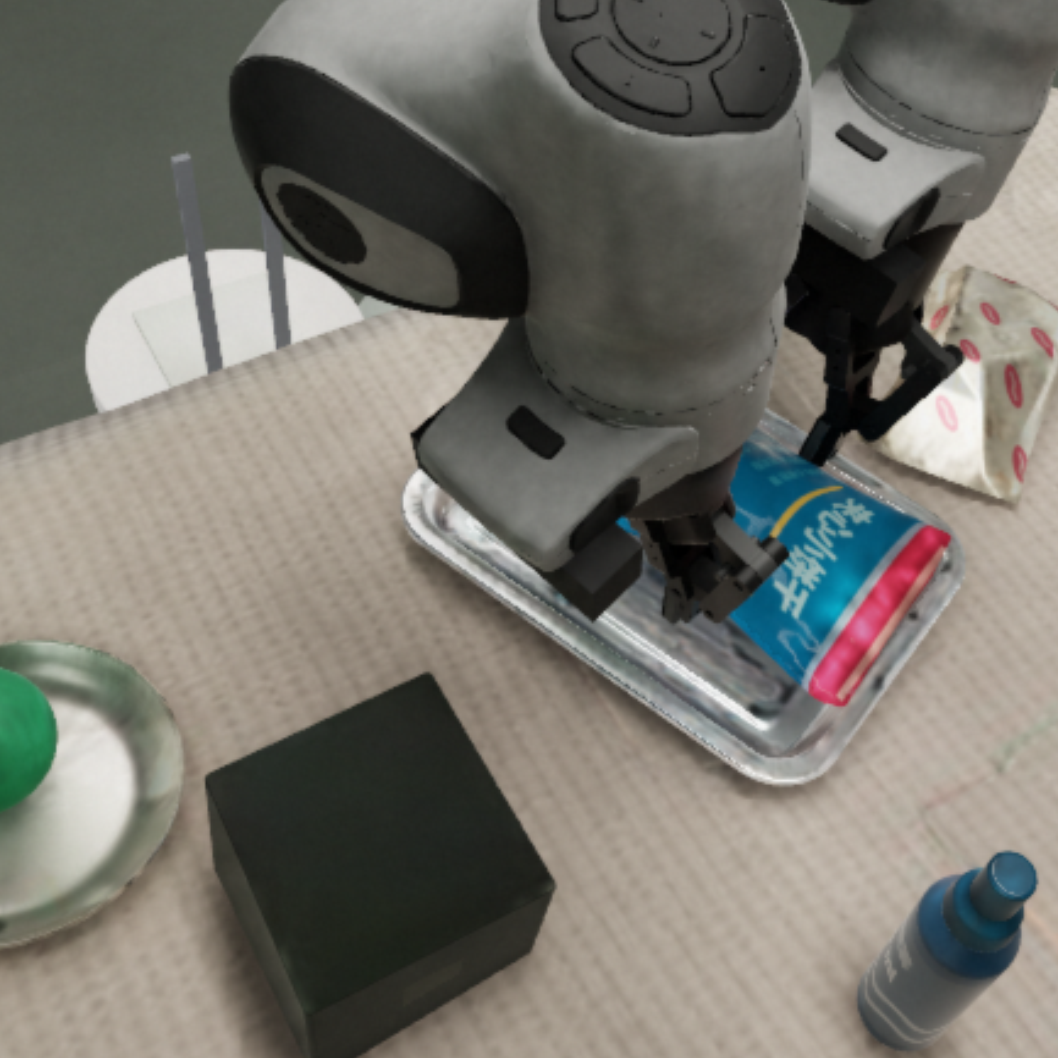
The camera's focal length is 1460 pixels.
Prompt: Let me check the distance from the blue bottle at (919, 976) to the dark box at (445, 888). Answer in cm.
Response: 18.3

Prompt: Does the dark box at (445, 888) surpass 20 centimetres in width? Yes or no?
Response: No

